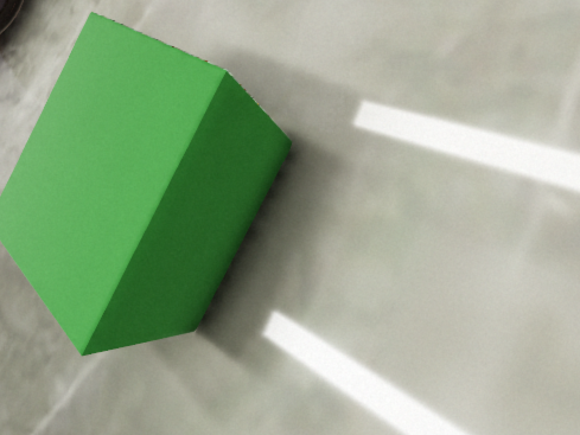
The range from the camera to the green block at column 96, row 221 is 8.7 cm.
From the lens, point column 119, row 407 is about 10.7 cm away.
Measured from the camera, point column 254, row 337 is 9.3 cm away.
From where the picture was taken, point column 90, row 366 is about 11.4 cm away.
